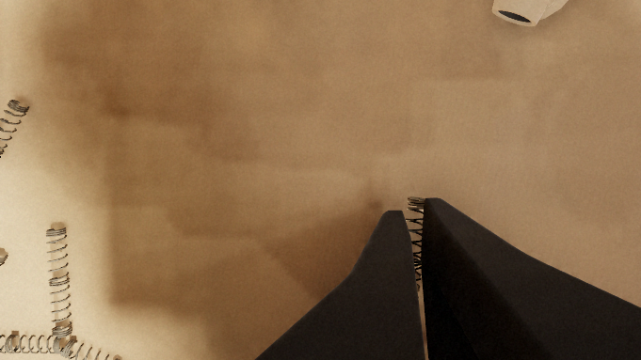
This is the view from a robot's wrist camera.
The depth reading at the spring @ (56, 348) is 12.1 cm.
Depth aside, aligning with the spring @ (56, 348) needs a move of 7.5 cm left and 3.5 cm down.
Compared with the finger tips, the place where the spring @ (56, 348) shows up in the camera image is lower.
